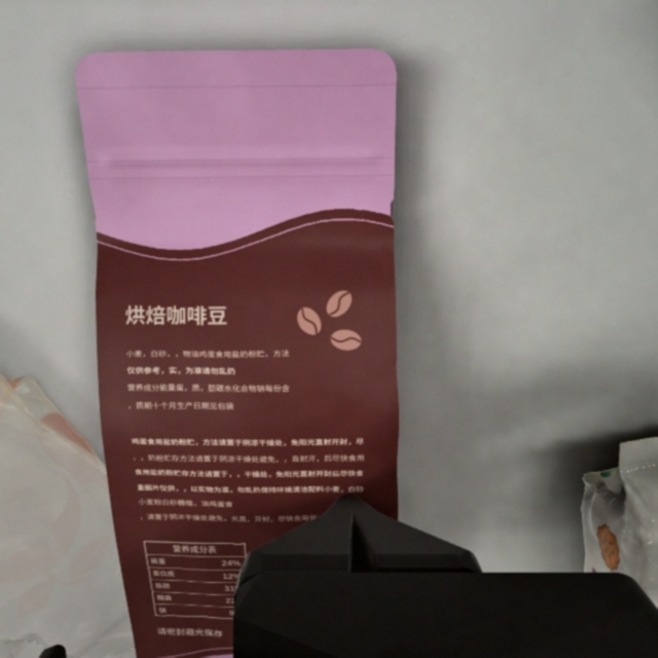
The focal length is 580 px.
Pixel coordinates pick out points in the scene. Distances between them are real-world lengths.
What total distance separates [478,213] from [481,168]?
14mm

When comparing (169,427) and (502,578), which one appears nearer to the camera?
(502,578)

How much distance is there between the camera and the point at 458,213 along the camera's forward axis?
0.190 meters

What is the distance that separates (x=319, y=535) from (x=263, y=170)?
104 millimetres

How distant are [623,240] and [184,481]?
0.531ft

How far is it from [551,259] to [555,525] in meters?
0.110

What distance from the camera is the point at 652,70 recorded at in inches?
6.87

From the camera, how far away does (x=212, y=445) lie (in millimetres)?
172

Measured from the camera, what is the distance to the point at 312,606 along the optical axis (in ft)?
0.311

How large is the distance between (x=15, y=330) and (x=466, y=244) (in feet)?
0.529

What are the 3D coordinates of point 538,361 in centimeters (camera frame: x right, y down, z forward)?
(7.5, 1.2, 20.7)

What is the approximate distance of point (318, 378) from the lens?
0.169 m

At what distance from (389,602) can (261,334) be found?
0.092m

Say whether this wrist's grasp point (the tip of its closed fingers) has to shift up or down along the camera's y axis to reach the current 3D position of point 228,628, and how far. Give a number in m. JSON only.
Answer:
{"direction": "down", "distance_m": 0.042}

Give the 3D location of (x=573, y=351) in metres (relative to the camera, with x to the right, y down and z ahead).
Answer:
(0.087, 0.008, 0.205)

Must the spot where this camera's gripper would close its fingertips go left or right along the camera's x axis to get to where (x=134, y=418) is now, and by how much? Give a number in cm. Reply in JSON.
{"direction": "left", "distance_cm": 6.4}

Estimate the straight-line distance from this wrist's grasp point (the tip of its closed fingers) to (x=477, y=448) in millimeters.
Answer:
65

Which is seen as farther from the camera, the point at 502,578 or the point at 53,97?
the point at 53,97

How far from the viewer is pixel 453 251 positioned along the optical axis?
0.194m

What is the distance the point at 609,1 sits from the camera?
169mm

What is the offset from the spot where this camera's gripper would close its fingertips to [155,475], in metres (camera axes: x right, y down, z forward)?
(-0.059, -0.013, -0.005)

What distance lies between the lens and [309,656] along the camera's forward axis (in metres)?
0.089

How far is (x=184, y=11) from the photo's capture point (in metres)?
0.171

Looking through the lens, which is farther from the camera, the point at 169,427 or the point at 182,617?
the point at 182,617

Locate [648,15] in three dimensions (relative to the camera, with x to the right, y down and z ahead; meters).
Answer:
(0.094, -0.092, 0.170)

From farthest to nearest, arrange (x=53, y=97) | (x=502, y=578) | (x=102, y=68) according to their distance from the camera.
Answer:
(x=53, y=97) → (x=102, y=68) → (x=502, y=578)

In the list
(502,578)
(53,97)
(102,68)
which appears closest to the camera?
(502,578)
